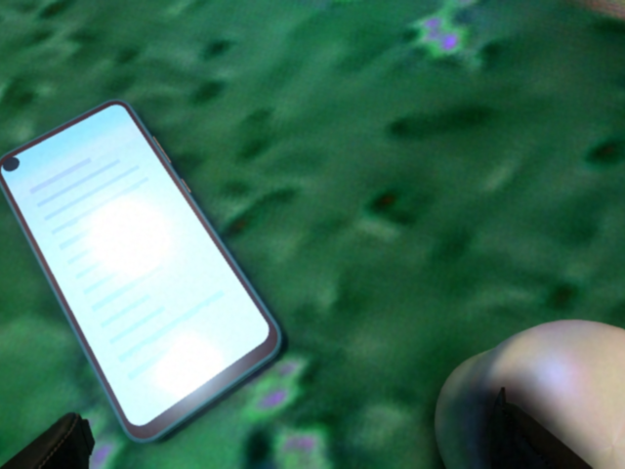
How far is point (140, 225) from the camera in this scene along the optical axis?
0.212m

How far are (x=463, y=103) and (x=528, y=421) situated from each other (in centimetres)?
20.2

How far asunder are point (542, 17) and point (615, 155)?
0.335 feet

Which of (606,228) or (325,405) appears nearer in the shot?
(325,405)

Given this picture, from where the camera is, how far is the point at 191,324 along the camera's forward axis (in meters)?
0.196

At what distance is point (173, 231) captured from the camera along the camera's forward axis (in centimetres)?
21.2

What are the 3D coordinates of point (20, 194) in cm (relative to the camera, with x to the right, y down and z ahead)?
(-14.6, -2.0, 21.7)

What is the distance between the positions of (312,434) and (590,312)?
0.143 m

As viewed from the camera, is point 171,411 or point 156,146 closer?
point 171,411

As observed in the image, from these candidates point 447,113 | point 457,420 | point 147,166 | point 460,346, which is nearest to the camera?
point 457,420

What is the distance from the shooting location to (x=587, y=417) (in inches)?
5.14

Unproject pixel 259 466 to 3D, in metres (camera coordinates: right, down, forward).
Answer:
(-0.023, 0.098, 0.185)

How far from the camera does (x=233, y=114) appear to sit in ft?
0.811

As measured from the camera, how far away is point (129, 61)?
0.260 meters

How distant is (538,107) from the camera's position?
25.1 cm

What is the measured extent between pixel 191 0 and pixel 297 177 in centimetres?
14.3

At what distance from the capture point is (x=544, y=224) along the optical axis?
0.226 m
